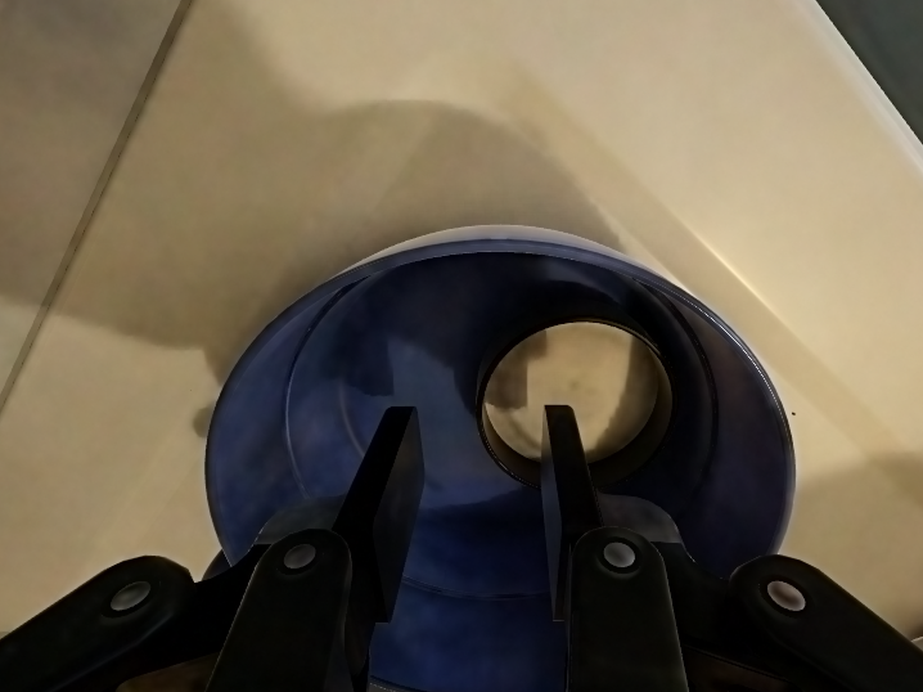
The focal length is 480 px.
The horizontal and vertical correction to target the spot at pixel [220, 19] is 5 cm left and 8 cm up.
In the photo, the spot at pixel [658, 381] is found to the right of the gripper.
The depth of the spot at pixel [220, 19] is 10 cm.
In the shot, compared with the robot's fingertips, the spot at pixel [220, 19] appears higher.
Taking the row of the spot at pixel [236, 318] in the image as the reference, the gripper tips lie below it.
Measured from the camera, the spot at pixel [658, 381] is 13 cm away.
